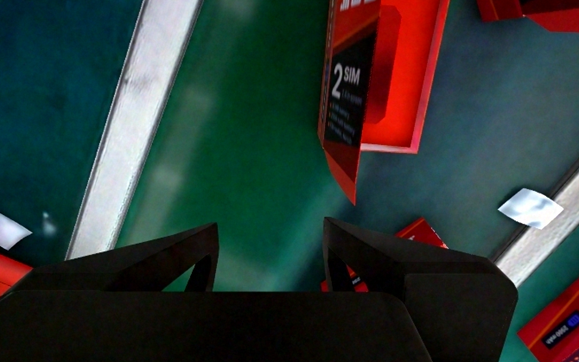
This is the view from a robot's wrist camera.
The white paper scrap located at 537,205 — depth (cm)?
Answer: 34.6 cm.
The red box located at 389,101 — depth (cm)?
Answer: 27.7 cm.
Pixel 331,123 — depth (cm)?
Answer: 24.9 cm.
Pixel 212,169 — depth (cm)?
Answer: 33.7 cm.
